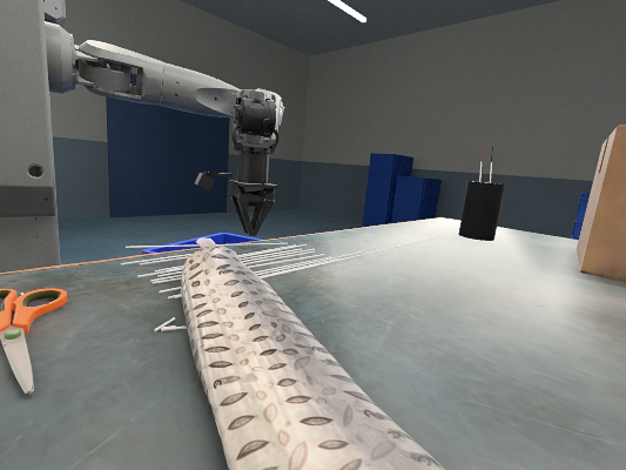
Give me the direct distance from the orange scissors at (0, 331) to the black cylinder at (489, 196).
approximately 100.0 cm

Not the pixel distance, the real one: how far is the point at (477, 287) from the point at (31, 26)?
approximately 98.5 cm

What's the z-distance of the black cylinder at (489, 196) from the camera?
approximately 92.5 cm

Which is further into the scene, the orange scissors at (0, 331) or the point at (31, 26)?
the point at (31, 26)

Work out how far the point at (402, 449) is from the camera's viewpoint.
approximately 17.0 cm

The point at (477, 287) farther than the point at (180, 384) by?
approximately 28.9 cm

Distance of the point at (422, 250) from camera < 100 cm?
yes

